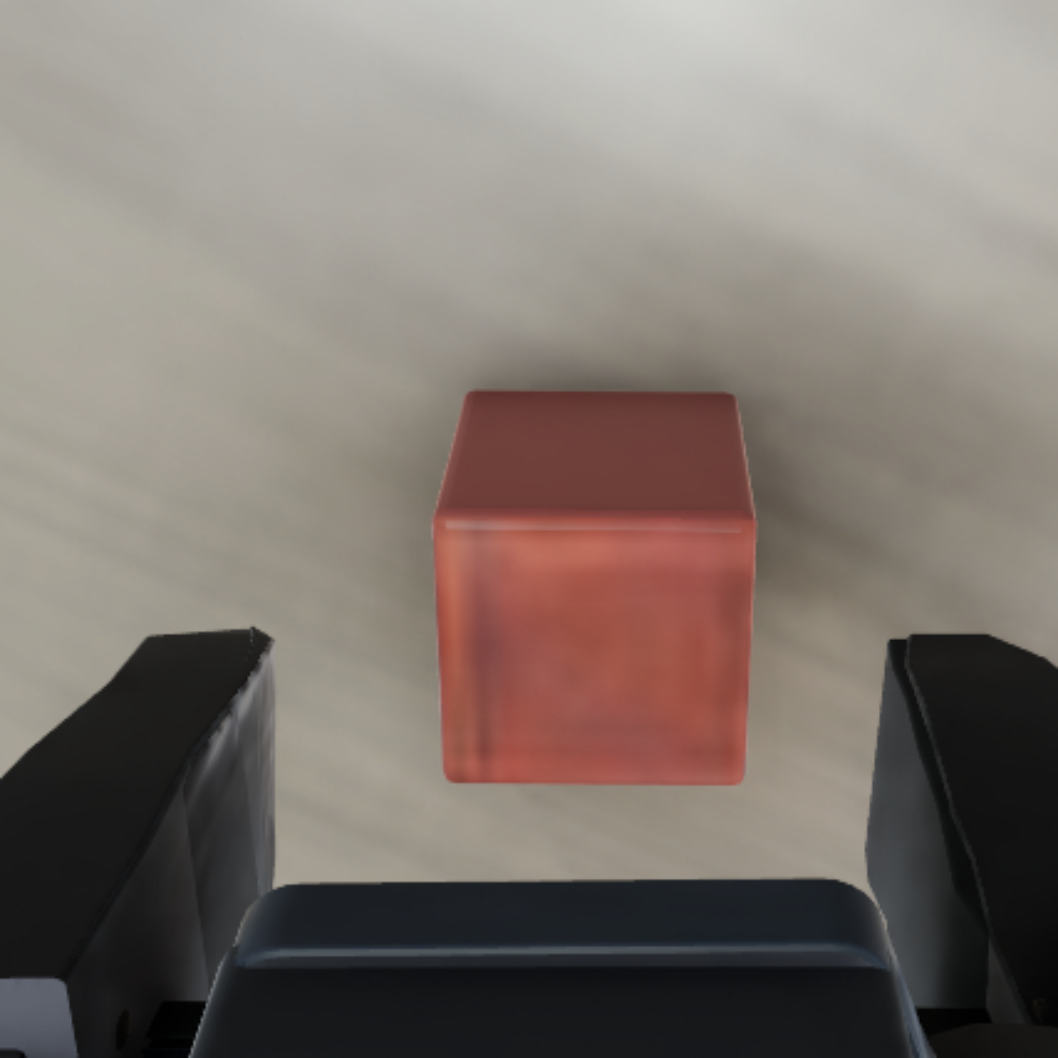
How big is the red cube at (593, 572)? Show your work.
Actual size ≈ 4.0 cm
Edge pixels: (593, 392), (593, 785)
Size in pixels = 785 - 392 = 393 px
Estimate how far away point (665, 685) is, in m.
0.15
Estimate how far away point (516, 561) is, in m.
0.15
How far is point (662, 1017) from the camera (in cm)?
6.3
